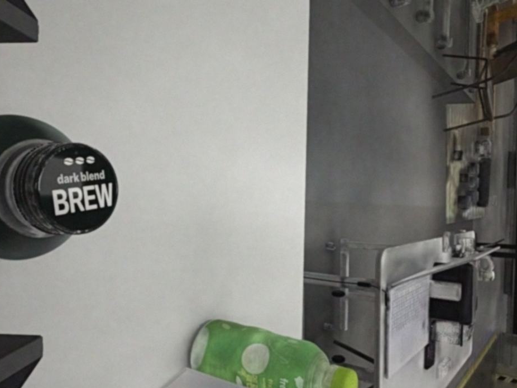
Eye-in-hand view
(1) How far are the gripper fingertips from the green bottle at (x=266, y=358)?
Solution: 26.4cm.
(2) How far are the gripper fingertips from point (x=128, y=0)?
Solution: 25.6cm.
(3) How far are the gripper fingertips from point (x=21, y=322)?
Solution: 17.5cm.
(4) How far are the gripper fingertips from point (x=84, y=105)?
Solution: 18.8cm.
